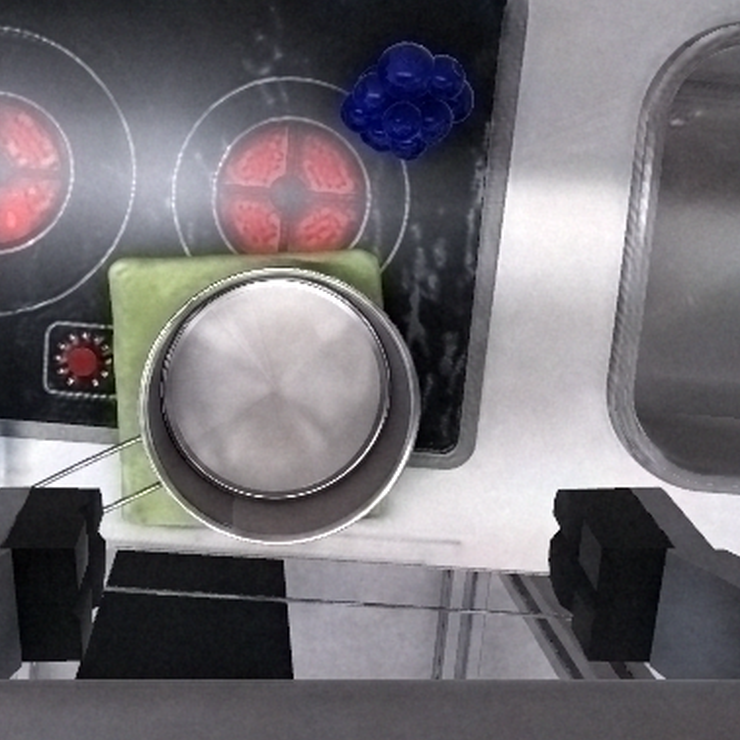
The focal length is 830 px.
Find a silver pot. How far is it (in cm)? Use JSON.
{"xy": [300, 386], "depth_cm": 32.5}
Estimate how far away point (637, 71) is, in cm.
32.5
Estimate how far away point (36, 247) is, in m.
0.32
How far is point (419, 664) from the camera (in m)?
0.92
